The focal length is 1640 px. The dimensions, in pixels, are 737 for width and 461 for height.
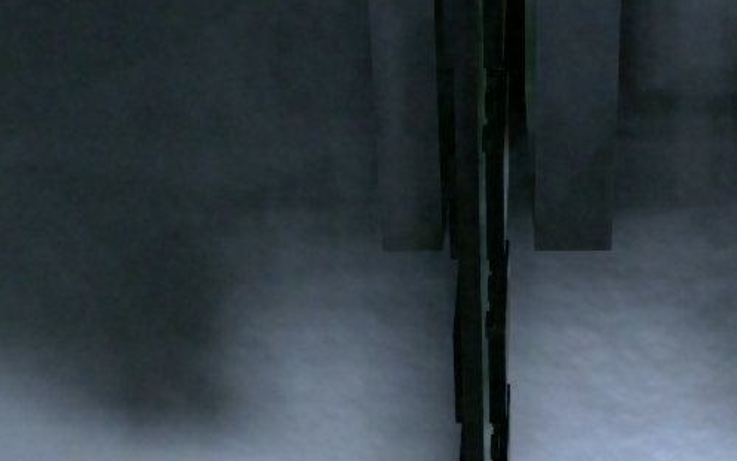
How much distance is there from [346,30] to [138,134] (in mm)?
19

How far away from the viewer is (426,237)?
109 millimetres

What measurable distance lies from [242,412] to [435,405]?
0.057ft

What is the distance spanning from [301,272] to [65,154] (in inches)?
0.85

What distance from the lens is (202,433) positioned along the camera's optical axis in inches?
5.91

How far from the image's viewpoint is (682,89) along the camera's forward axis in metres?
0.13

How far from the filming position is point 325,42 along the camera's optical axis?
0.13m

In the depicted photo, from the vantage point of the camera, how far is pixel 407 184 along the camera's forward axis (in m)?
0.11

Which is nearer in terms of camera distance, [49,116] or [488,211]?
[488,211]

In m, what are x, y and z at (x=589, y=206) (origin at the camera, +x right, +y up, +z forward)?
(0.014, 0.002, 0.106)

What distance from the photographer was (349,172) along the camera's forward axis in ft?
0.43

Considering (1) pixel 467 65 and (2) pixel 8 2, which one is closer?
(1) pixel 467 65

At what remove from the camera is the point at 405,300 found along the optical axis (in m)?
0.14

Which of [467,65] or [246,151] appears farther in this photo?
[246,151]

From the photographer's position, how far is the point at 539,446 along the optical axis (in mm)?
149

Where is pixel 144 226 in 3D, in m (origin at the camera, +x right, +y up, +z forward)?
(-0.018, 0.000, 0.137)

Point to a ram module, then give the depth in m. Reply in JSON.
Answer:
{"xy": [485, 147], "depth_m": 0.102}
